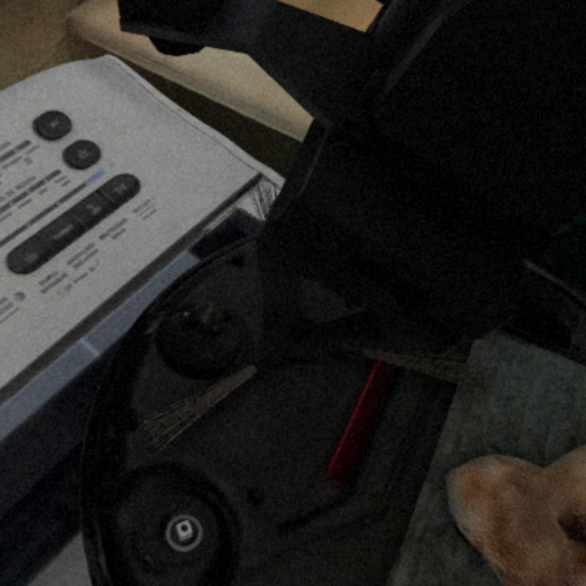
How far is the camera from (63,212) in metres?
0.479

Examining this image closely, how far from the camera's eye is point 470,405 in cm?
35.7

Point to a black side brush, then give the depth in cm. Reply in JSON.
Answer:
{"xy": [254, 368], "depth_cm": 34.8}

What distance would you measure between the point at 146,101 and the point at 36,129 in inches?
3.55

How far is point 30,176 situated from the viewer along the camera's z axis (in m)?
0.481

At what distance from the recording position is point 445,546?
0.316m

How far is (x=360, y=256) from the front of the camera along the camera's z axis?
0.216 metres

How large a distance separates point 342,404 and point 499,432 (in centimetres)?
7.2

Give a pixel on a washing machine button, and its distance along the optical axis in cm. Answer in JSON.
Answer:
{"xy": [87, 152], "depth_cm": 50.2}

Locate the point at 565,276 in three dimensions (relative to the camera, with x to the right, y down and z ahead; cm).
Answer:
(36.4, -2.2, 102.5)

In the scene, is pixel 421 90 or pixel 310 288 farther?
pixel 310 288

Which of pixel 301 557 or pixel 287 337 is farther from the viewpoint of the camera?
pixel 301 557

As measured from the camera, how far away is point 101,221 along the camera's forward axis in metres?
0.483

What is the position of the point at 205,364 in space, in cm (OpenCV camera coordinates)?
(-4.1, 3.4, 35.7)

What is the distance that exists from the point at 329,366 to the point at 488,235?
168 millimetres

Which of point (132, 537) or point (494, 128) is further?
point (132, 537)

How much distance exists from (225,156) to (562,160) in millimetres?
388

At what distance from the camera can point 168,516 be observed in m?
0.315

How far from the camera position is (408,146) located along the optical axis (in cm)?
18.0
